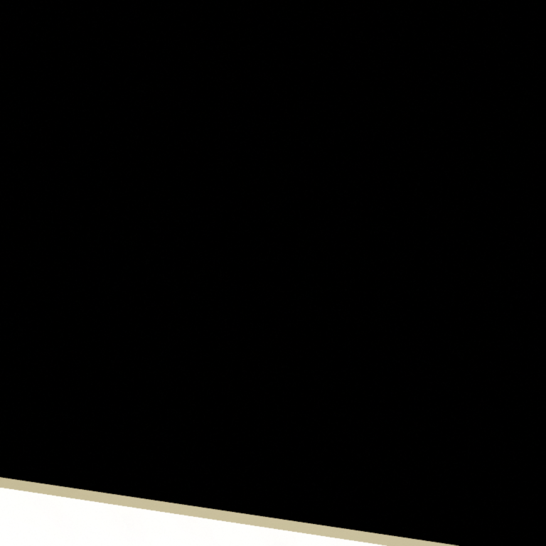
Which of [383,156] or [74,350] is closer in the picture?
[383,156]

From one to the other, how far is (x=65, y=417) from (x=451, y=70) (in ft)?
2.922

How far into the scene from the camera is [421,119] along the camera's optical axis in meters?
3.295

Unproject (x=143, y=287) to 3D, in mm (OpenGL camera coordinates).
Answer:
(-214, -24, -3485)

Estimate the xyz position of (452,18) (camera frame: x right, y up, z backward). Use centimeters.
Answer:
(27.6, 39.2, -325.2)

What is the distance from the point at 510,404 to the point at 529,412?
0.032m

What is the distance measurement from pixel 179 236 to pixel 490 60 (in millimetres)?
590

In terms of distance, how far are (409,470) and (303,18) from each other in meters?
0.744

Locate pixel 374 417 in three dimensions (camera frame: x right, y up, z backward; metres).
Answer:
(0.163, -0.233, -3.406)

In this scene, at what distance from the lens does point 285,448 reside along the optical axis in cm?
346.2

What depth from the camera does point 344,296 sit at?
3.385 metres

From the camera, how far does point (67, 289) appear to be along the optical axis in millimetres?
3527

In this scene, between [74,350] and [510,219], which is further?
[74,350]

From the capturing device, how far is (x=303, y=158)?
11.035 ft

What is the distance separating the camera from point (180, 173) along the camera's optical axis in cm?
342.9

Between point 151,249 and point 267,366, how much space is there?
271 millimetres

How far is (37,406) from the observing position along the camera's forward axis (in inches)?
141.01

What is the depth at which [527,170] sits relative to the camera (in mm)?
3260

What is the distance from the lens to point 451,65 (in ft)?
10.714

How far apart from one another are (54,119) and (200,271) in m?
0.350
